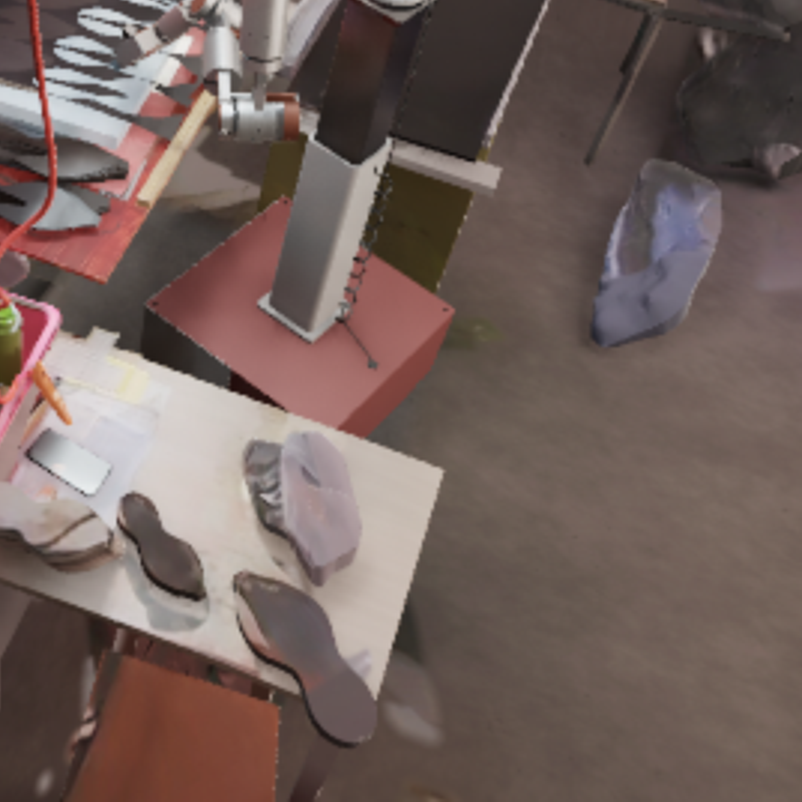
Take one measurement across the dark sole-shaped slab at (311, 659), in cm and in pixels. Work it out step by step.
Actual size ≈ 35.8 cm
Edges: (239, 571), (371, 732)
Apparent size = √((371 − 239)² + (732 − 571)²) = 208 px
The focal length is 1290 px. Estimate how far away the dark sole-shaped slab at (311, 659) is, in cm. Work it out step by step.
Distance = focal length × actual size ÷ apparent size = 1290 × 35.8 ÷ 208 = 222.0 cm
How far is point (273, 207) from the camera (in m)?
3.499
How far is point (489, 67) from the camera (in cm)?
344.7
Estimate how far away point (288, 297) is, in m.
3.179
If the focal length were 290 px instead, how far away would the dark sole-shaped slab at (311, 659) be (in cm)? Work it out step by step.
Distance = focal length × actual size ÷ apparent size = 290 × 35.8 ÷ 208 = 49.9 cm
